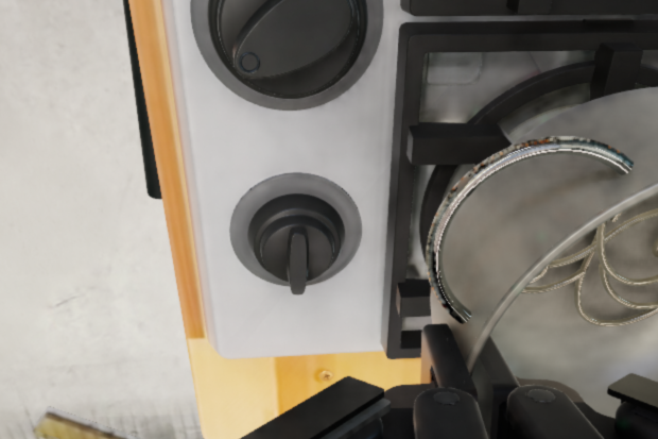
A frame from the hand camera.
tool-frame up/down offset to the stove knob at x=308, y=243: Up: 9 mm.
lateral correction for the curved metal wire at x=599, y=245: Right.
lateral correction for the stove knob at x=308, y=243: Left: 40 mm.
the curved metal wire at x=599, y=245 height off gripper centerline, wrist view: Up: 20 mm.
the stove knob at x=308, y=243 depth from viewpoint: 233 mm.
